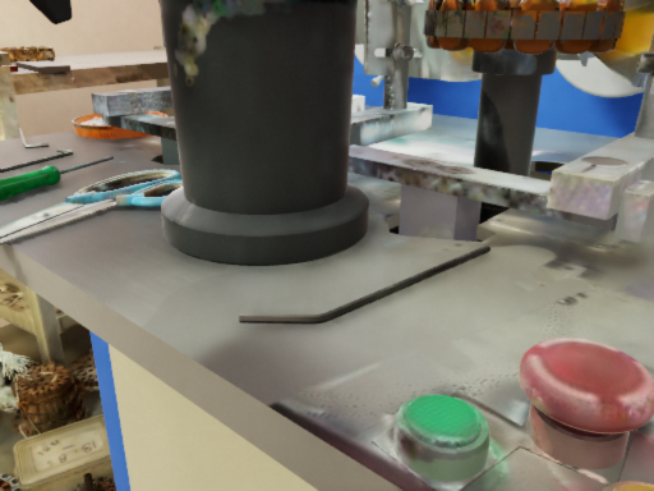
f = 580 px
I want to know how far the green screwdriver at (41, 177) is from the camera. Round it. Tell me briefly.

Approximately 44 cm.

Give the depth of the blue handled scissors at (88, 198) relative to the camera. Round it. Tell me briefly.

The blue handled scissors at (88, 198) sits about 41 cm away.

From the camera, how far is the long hex key at (341, 311)? Round it. Tell me briefly.

Somewhere near 26 cm.

Depth reading at the red button at (575, 379)? Round it. Tell me briefly.

17 cm or so.

distance from camera to pixel (646, 376)? Round it. Tell me briefly.

Close to 17 cm.

Please tell me the depth of pixel (194, 68) as seen from the camera. Round it. Tell me briefly.

It's 29 cm away.

How far back from the lens is pixel (307, 155)? Round it. Tell me briefly.

I'd say 31 cm.

How distant is pixel (646, 376) from the green screwdriver at (41, 177)? Round it. Tell me briefly.

Roughly 43 cm.

